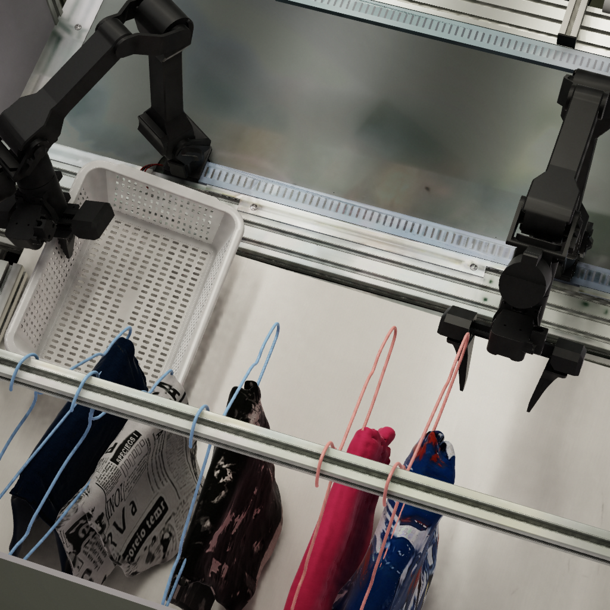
Question: closer to camera: the white plastic basket at pixel 97,187 or the blue hanger at pixel 44,499?
Answer: blue hanger

Question: Work out how far the pink hanger at pixel 465,341 is from the camera's viewpoint. Report lengths in centimeters. Digits only.
Answer: 198

Question: What's the depth of pixel 522,72 in this frame (centimeters)? Digits only.
Answer: 257

Question: what is distance of pixel 526,503 to the camera
Report lengths in centimeters. Digits only.
Answer: 226

Question: which one is more distant the aluminium clothes rack at pixel 529,529 or pixel 274,97
Answer: pixel 274,97

Question: So how far away from us is pixel 341,579 in this picture (centimeters)? Digits only.
Answer: 205

Question: How far does pixel 16,59 lie from the point of view of this shot (centimeters)? Digits only.
Answer: 255

